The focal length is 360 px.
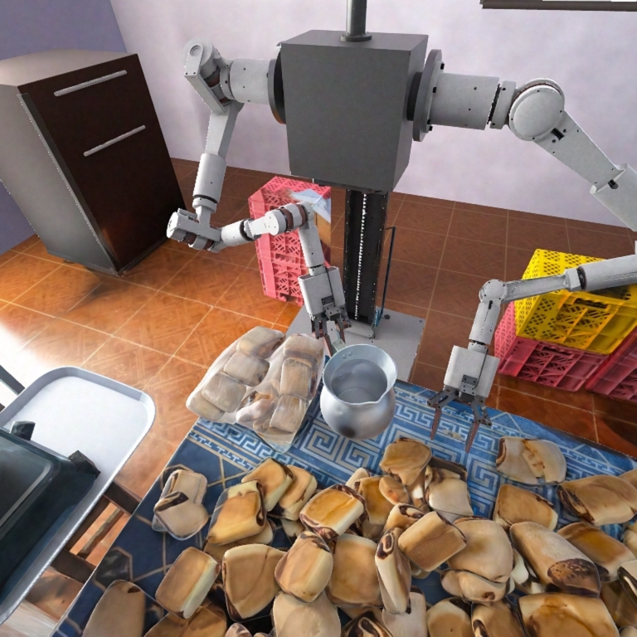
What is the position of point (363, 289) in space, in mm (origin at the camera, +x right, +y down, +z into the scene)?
(185, -117, 1487)

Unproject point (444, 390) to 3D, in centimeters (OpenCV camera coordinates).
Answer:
(25.2, 14.4, 72.8)

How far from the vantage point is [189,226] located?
88.3 cm

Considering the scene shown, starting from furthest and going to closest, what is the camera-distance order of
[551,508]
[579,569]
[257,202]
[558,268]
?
[257,202], [558,268], [551,508], [579,569]

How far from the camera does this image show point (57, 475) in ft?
2.286

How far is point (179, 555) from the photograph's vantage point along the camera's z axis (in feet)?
2.385

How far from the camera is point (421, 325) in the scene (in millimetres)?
1617

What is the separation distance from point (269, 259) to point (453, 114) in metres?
1.490

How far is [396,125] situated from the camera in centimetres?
75.2

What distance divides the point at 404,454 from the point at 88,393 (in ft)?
2.659

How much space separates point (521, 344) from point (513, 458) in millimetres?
1038

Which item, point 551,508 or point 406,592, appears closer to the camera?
point 406,592

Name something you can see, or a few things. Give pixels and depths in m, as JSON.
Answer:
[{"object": "grey tray", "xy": [59, 406], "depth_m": 0.921}, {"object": "steel jug", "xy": [357, 415], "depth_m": 0.738}, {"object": "pink crate", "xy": [549, 372], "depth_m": 1.761}, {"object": "pastry", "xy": [260, 583], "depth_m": 0.656}]

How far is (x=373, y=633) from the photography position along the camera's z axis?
1.894 feet

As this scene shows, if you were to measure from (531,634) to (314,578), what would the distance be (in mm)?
369

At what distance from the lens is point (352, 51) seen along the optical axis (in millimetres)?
695

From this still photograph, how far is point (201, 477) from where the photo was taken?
804mm

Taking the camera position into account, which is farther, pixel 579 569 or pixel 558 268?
pixel 558 268
